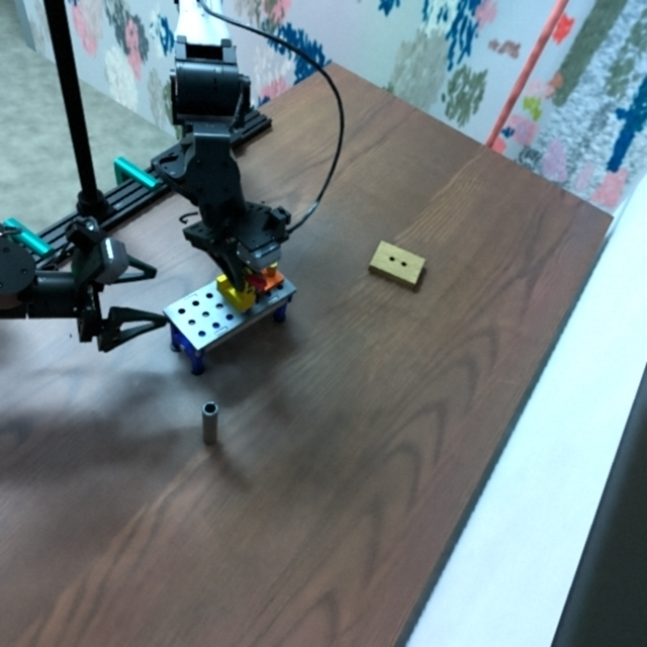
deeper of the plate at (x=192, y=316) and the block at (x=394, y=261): The block
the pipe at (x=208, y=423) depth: 682 mm
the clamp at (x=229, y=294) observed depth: 749 mm
